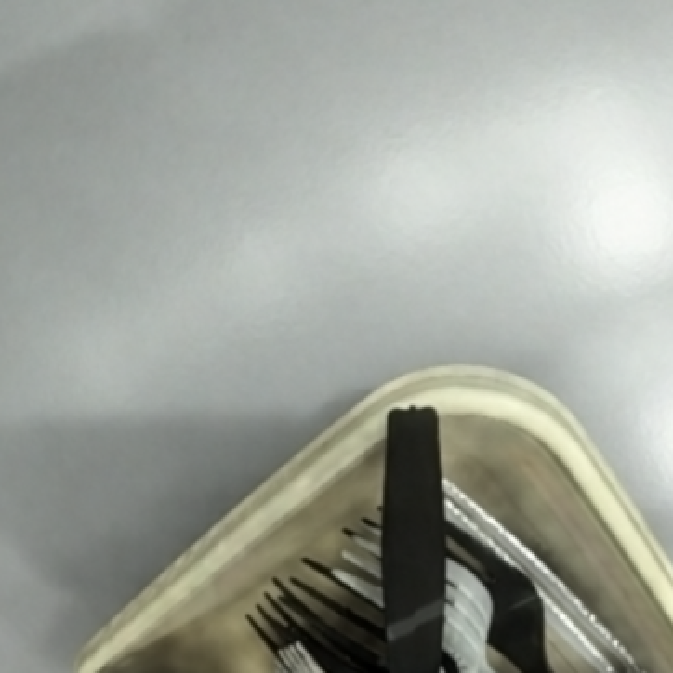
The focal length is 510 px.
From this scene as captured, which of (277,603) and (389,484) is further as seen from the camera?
(277,603)

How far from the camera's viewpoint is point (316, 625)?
0.121m

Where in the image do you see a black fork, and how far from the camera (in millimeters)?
(417, 434), 77 millimeters

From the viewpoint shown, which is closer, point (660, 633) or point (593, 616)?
point (660, 633)

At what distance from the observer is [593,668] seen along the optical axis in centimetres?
12.0

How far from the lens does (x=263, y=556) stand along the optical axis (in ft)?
0.360

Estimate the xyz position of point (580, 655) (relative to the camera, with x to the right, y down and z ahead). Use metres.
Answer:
(0.074, 0.095, 0.121)

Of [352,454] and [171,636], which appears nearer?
[352,454]

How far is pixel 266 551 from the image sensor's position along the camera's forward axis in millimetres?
107

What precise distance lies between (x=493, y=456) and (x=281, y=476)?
48 mm

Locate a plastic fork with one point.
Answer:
[638,672]

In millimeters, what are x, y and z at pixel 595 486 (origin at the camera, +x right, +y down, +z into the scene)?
(43, 24, 75)

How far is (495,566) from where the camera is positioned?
116mm

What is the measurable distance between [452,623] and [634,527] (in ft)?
0.170

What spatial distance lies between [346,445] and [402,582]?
2.7 centimetres

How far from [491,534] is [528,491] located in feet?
0.091

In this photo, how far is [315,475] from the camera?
85mm

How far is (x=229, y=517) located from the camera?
94mm

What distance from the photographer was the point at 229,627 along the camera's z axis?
141 mm
